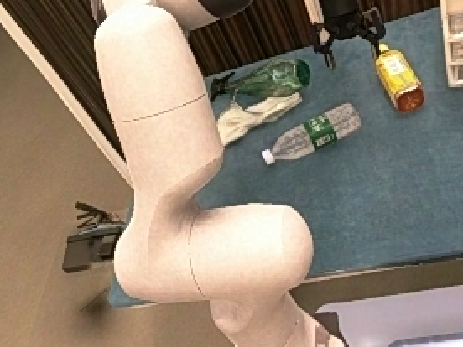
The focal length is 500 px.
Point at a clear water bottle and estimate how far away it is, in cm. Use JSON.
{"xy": [316, 131], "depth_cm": 109.8}
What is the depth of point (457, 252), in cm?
86.3
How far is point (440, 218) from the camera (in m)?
0.915
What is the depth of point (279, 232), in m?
0.548
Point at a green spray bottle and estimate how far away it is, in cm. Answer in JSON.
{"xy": [255, 84], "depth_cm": 127.6}
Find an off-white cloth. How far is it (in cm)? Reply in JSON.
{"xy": [270, 109], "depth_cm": 124.6}
